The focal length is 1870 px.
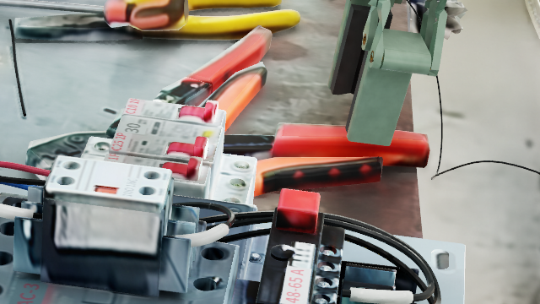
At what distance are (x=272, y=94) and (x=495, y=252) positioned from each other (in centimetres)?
117.6

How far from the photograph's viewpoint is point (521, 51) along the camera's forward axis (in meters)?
2.698

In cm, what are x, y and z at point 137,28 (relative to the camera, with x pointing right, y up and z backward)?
(-7.6, 7.1, -107.9)

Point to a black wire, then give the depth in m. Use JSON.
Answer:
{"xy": [196, 239], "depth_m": 0.626}

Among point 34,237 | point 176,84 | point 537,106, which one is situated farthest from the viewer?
point 537,106

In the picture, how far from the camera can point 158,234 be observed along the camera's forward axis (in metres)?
0.619

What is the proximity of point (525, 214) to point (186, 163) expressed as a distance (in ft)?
4.967

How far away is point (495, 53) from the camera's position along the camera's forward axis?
2.685 meters

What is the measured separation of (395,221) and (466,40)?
1.800 m

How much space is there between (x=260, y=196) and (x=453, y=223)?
1313 mm

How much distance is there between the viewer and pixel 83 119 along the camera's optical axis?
1005 millimetres

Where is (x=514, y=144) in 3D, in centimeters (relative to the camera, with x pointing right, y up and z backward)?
(31.8, 0.9, -243.7)

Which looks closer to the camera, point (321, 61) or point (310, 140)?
point (310, 140)

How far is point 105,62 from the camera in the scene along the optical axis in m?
1.068

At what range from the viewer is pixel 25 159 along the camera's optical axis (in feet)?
3.152

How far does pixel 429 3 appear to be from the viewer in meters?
0.915

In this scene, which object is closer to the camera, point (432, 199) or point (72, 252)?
point (72, 252)

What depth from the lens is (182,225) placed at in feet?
2.062
